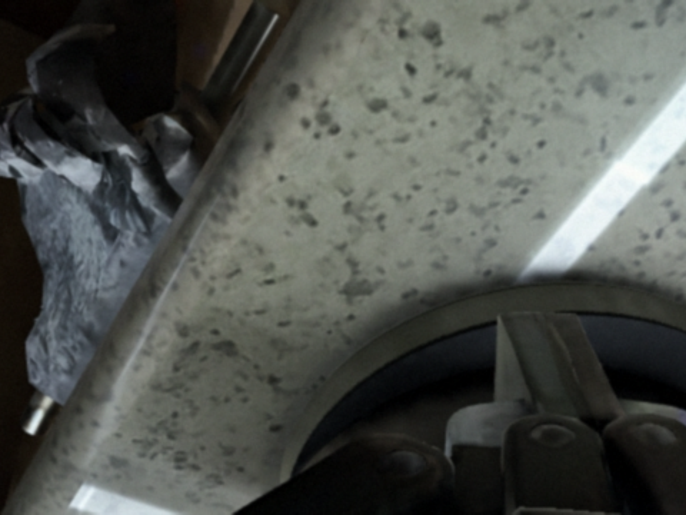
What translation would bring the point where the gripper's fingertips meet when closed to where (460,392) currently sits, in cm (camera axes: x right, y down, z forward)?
(0.0, 1.8, 10.3)

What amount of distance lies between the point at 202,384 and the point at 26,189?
0.17m

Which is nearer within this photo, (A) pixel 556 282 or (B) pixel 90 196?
(A) pixel 556 282

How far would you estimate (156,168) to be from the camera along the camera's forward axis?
1.080 feet

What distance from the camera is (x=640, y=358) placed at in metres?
0.28

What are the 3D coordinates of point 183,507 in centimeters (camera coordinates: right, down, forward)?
(-5.0, 7.8, 32.8)

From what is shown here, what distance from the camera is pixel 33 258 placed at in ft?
2.60

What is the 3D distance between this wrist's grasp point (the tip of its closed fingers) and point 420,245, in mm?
105

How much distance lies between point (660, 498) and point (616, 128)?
158 millimetres

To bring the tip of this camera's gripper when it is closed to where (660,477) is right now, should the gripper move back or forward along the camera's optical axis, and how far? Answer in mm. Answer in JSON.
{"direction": "back", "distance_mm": 55}

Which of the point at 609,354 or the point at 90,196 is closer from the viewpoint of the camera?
the point at 609,354

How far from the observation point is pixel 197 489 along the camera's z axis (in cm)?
32.4

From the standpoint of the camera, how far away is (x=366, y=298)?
28.2cm

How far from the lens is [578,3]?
23.4cm

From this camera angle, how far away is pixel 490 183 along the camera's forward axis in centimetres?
26.2

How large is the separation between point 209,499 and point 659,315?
0.490ft

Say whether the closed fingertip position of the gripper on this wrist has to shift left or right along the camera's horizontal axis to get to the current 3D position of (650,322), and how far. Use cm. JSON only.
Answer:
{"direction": "right", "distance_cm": 5.0}

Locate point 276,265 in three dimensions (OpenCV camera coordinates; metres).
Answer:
(-0.017, 0.002, 0.274)

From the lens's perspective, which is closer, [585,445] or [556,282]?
[585,445]

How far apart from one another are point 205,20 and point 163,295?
1.348ft

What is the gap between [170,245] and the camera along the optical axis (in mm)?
278

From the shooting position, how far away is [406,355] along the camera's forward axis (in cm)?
27.5

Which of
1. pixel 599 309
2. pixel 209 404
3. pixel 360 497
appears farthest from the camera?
pixel 209 404

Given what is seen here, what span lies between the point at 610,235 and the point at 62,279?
205 mm

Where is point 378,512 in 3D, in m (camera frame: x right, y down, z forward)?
(0.004, 0.027, 0.110)

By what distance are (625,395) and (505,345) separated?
0.12 metres

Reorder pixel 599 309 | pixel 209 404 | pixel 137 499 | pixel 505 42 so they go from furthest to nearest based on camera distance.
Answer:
pixel 137 499
pixel 209 404
pixel 599 309
pixel 505 42
